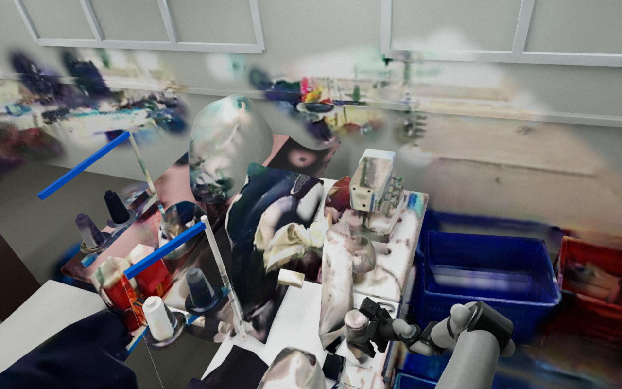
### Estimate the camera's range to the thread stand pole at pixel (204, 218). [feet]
Around 3.3 ft.

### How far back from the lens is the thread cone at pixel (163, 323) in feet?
Around 3.3 ft.

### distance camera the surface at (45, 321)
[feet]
Around 4.9 ft.

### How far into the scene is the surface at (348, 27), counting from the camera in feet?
Around 6.8 ft.

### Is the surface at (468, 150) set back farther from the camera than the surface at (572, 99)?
Yes.

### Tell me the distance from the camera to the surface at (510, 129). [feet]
Around 6.8 ft.

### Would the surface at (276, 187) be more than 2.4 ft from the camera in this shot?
Yes.

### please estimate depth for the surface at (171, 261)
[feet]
Around 5.4 ft.

